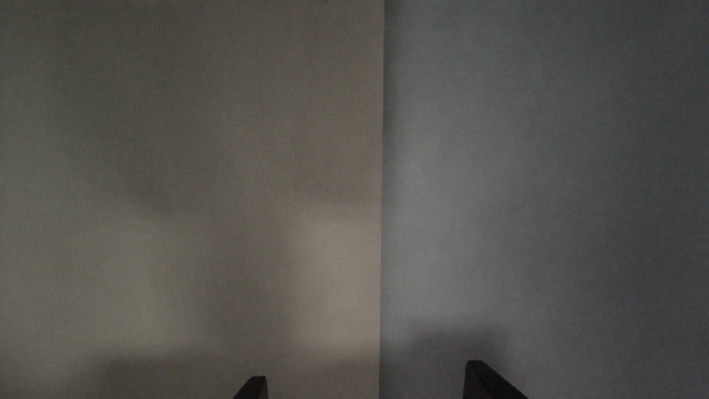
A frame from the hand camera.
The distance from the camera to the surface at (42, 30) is 8.9 centimeters.
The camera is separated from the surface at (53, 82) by 9.3 centimeters.
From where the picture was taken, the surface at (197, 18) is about 8.9 centimeters away.
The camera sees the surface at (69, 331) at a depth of 11.4 centimeters.
